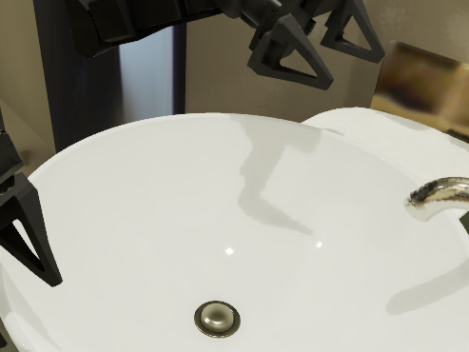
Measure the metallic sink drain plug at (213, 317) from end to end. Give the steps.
True span ≈ 3.4 cm
Edge pixels: (201, 317), (232, 317)
Span in pixels = 232 − 201 = 31 px
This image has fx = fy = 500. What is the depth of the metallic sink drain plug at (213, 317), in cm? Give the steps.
Depth = focal length × true span ÷ span in pixels = 500 × 3.4 ÷ 31 = 54.8 cm
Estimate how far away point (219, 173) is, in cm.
66.5
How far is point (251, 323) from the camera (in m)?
0.561
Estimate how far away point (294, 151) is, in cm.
64.5
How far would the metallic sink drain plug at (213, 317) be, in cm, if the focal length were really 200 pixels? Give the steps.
Depth = focal length × true span ÷ span in pixels = 200 × 3.4 ÷ 31 = 21.9 cm
